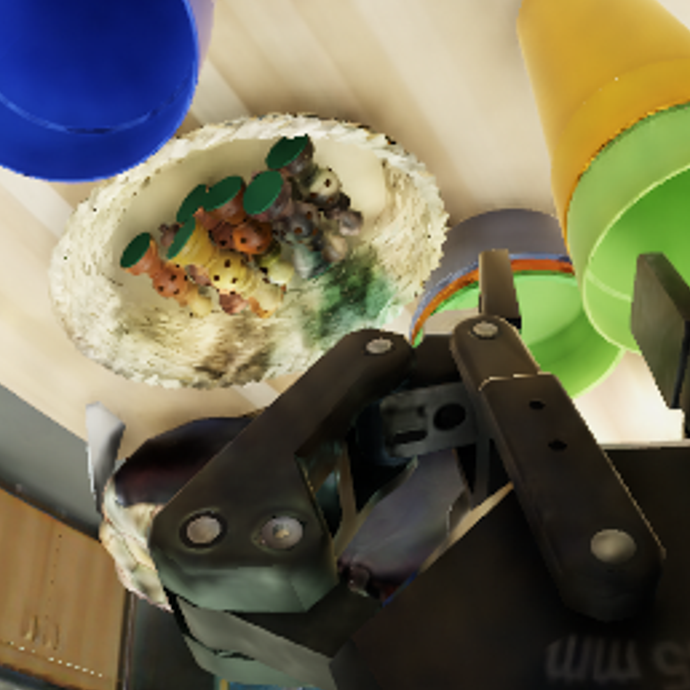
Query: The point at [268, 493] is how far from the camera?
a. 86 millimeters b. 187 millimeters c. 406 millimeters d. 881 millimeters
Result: a
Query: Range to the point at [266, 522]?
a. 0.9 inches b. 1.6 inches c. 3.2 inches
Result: c
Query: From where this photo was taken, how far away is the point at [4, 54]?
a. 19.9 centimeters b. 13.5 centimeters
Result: a
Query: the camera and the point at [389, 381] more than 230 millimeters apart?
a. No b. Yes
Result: a
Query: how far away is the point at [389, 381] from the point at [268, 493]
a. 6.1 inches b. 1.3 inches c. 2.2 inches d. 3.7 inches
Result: b
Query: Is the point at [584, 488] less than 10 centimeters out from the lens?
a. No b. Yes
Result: b
